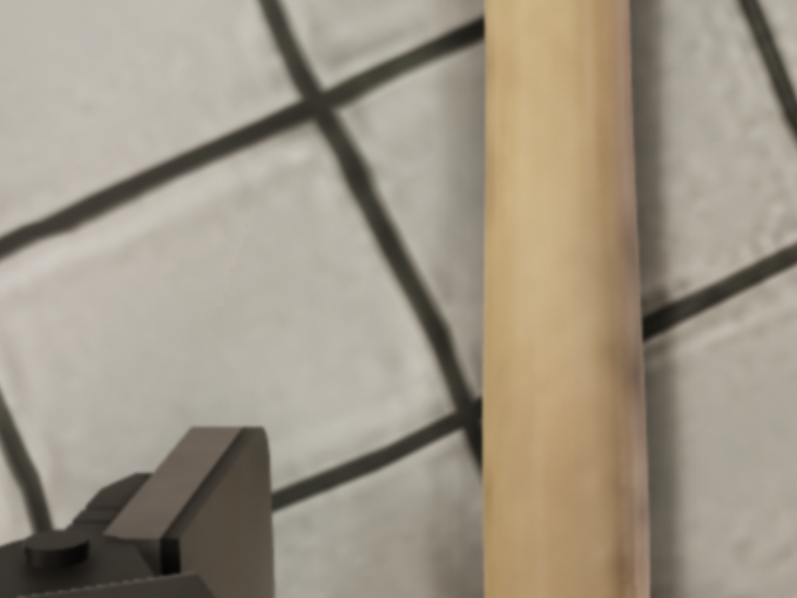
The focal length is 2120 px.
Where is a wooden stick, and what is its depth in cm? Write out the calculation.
Pixel: (596, 507)
Opposite edges: (486, 189), (634, 188)
Apparent size = sqrt((634 - 486)^2 + (189 - 188)^2) = 148 px
True size: about 1.6 cm
Distance = focal length * true size / apparent size = 2120 * 1.6 / 148 = 22.9 cm
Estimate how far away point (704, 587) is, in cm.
24.2
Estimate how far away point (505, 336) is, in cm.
22.5
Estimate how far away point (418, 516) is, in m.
0.242
